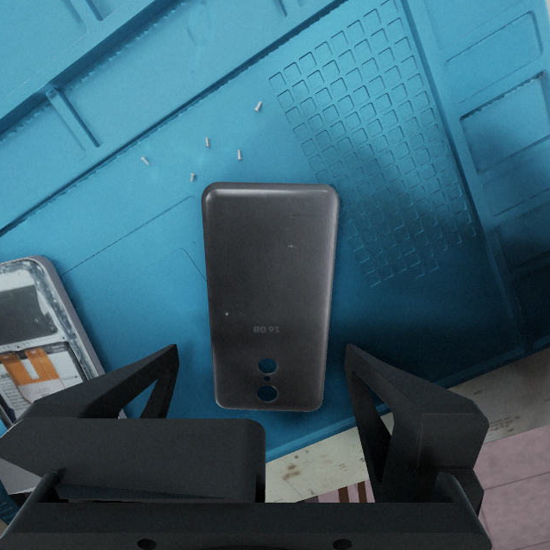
What distance separates the dark phone back cover at x=295, y=234 from the camera?
[A] 166 mm
[B] 359 mm
[A] 166 mm
Relative to the point at x=203, y=25, how far back does the point at x=462, y=351 sit?
[A] 38 mm
[B] 82 mm
[C] 56 mm
[C] 56 mm
How far away from the viewer does the point at x=267, y=444 sit?
[A] 449 mm
[B] 223 mm
[B] 223 mm
